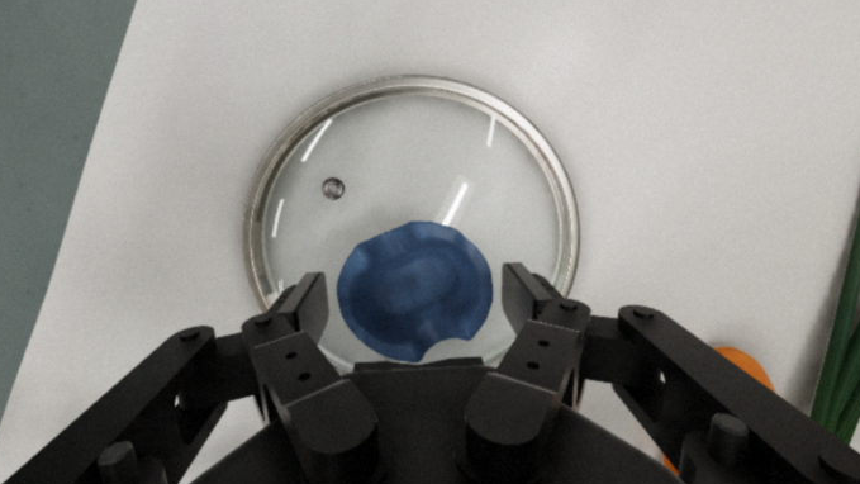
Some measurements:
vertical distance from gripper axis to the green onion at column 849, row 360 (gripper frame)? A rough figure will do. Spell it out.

down: six centimetres

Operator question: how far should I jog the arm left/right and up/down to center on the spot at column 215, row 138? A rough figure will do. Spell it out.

left: ten centimetres, up: six centimetres

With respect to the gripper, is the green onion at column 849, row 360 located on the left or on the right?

right

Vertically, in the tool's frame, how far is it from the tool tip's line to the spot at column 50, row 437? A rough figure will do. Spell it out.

down: twelve centimetres

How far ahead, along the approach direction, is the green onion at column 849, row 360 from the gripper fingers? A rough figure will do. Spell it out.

three centimetres

